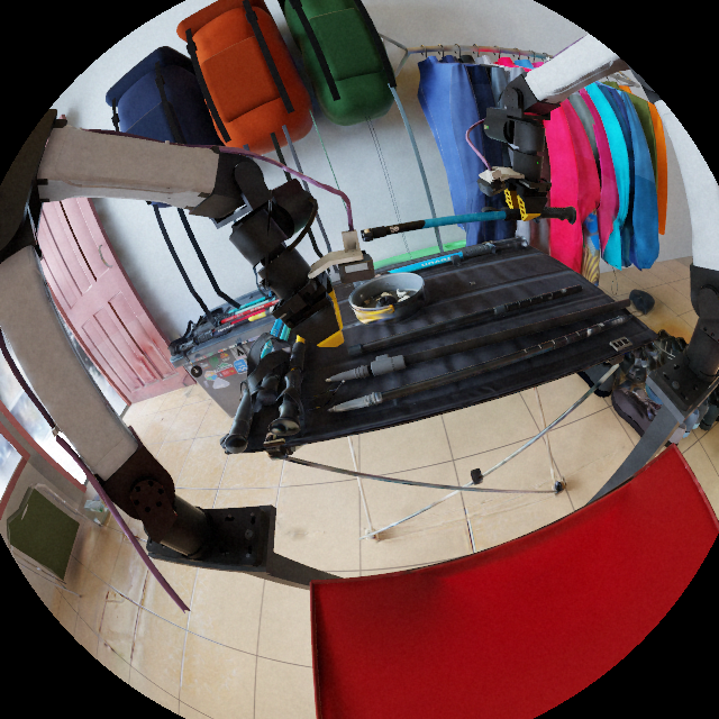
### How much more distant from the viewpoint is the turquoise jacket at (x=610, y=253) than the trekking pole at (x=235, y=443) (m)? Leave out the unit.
0.277

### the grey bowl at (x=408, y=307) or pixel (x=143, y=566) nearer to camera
grey bowl at (x=408, y=307)

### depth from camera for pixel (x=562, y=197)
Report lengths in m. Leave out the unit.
0.565

